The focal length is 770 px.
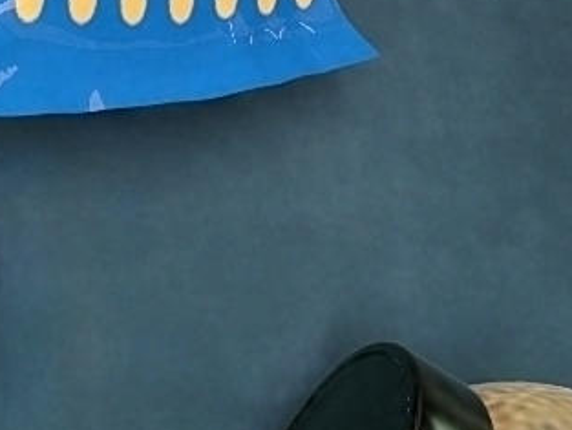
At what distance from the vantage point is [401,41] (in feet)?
0.826

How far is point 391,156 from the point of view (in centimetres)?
24.0

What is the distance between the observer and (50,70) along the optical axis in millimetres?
170

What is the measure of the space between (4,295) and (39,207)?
0.94 inches

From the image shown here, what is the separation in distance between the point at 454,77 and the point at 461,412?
13.2 centimetres

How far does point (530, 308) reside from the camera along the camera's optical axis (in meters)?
0.247

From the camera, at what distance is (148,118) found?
0.211 metres

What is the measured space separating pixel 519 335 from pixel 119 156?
131 millimetres

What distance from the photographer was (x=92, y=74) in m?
0.174

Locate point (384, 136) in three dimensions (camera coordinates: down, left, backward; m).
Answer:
(-0.025, -0.030, -0.241)

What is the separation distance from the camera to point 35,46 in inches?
6.70

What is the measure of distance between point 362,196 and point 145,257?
0.227 ft

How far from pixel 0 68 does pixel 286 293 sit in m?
0.097

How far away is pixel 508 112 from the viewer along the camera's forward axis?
0.861 ft

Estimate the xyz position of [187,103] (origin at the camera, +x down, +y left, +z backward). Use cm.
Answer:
(-3.2, 2.8, -21.7)

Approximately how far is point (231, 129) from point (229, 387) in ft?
0.234

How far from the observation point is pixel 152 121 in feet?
0.693

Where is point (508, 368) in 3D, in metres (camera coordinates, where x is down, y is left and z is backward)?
(0.045, -0.065, -0.239)
